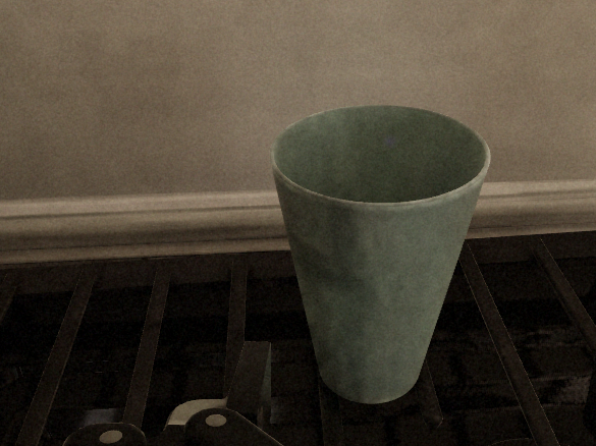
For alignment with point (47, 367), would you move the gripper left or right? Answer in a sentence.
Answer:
Relative to my fingers, point (47, 367) is on my left.
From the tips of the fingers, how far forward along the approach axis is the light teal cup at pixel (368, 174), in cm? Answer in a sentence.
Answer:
Along the gripper's pointing direction, the light teal cup lies ahead of the fingertips by 14.0 cm.
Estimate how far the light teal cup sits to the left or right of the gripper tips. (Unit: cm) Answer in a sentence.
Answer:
Lining my fingers up with the light teal cup takes a sideways move of 0.5 cm left.
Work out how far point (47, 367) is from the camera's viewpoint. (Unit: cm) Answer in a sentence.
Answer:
The depth of point (47, 367) is 33.2 cm.
